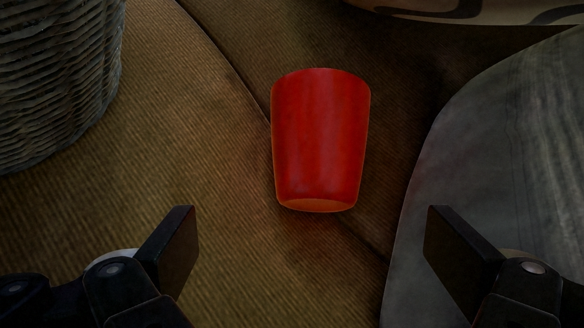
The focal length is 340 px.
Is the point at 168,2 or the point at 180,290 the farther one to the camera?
the point at 168,2

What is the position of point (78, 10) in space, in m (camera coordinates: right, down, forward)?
(-0.093, -0.067, 0.146)

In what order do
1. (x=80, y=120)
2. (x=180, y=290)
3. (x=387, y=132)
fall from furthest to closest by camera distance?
(x=387, y=132) > (x=80, y=120) > (x=180, y=290)

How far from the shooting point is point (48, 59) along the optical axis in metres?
0.151

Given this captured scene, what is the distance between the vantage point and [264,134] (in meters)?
0.275

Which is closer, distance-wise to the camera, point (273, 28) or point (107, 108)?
point (107, 108)

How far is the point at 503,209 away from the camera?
17.2cm

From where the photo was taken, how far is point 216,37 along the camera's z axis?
0.307m

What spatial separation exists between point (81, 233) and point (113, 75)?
0.361 feet

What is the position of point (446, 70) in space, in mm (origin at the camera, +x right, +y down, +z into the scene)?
(148, -90, 320)

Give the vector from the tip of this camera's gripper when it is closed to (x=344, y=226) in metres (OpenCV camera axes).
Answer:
(0.034, 0.028, 0.123)

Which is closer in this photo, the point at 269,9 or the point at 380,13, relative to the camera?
the point at 269,9

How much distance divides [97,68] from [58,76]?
2.8 cm

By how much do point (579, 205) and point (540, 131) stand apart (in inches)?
1.86

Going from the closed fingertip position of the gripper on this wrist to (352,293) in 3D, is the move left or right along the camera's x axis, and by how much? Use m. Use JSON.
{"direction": "right", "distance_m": 0.032}

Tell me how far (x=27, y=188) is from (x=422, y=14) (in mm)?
310

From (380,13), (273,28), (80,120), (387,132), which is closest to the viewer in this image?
(80,120)

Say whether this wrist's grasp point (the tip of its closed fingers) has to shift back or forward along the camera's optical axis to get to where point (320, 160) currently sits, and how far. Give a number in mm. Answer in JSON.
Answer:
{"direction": "forward", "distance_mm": 73}

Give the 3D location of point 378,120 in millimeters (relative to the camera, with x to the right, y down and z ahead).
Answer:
(76, -38, 294)

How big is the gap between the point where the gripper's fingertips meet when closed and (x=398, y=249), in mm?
91

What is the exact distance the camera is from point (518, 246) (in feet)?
0.533

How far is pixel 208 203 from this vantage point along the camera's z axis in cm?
22.2

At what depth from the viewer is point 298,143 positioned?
0.217 meters

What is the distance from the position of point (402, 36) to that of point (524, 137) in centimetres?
18.4

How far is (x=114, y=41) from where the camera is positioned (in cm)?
19.6

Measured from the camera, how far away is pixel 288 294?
20.3cm

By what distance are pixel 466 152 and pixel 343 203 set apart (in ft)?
0.272
